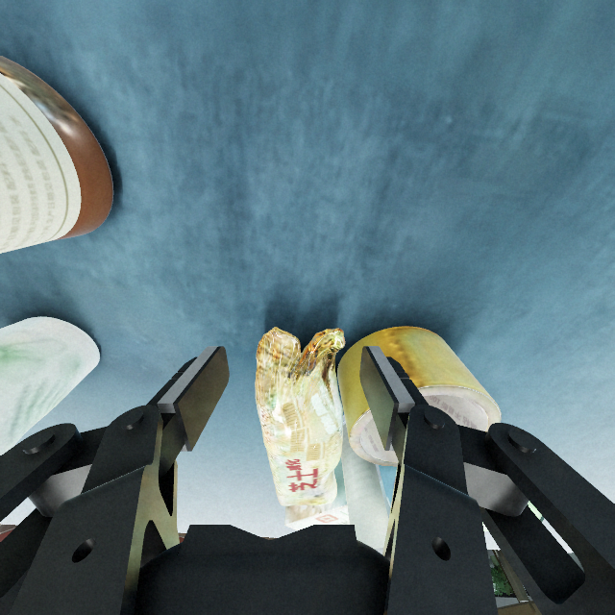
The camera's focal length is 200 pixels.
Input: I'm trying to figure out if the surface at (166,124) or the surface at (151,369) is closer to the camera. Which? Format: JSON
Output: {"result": "surface at (166,124)"}
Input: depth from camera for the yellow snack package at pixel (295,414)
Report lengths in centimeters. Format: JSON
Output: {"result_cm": 12.1}
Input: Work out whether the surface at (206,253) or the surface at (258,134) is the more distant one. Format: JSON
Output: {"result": "surface at (206,253)"}
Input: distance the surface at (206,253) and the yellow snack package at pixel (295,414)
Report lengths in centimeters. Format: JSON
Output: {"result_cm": 11.1}
